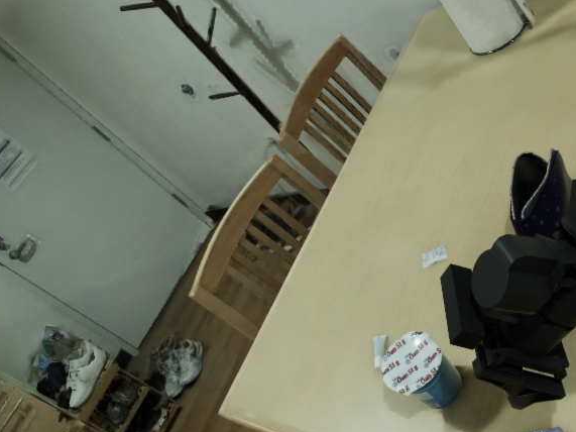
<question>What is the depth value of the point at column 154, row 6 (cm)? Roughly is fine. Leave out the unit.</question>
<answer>184</answer>
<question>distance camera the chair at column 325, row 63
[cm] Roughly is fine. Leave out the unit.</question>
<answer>173</answer>
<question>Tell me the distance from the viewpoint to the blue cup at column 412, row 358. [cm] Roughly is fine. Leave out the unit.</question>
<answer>79</answer>
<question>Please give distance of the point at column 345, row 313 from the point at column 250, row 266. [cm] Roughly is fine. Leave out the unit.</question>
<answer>45</answer>
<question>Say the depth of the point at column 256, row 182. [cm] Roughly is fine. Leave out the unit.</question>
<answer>150</answer>
